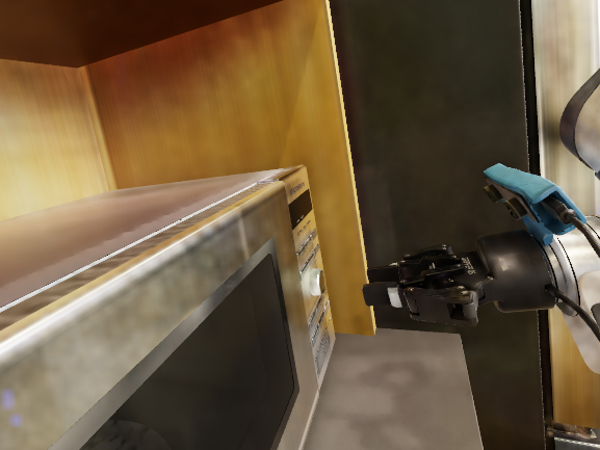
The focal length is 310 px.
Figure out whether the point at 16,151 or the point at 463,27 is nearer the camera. the point at 463,27
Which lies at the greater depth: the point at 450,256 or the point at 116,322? the point at 450,256
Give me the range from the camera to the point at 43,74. around 48.3 centimeters
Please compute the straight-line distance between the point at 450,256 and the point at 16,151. around 62.7 centimeters
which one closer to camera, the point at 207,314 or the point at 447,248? the point at 207,314
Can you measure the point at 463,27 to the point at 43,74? around 65.0 centimeters
